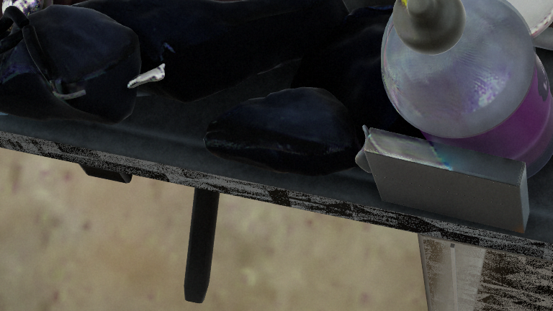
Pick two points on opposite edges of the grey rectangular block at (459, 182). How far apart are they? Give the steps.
Physical size ≈ 7.8 cm
Endpoints: (355, 158), (528, 198)
Apparent size = sqrt((528 - 355)^2 + (198 - 158)^2) = 178 px
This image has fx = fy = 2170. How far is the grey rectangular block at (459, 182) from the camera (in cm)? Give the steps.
Depth = focal length * physical size / apparent size = 2170 * 7.8 / 178 = 95.1 cm
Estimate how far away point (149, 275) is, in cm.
207.8
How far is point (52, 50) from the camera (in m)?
0.964
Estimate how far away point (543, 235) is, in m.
1.008
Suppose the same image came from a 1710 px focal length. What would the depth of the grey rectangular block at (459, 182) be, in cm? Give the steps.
Depth = focal length * physical size / apparent size = 1710 * 7.8 / 178 = 74.9 cm
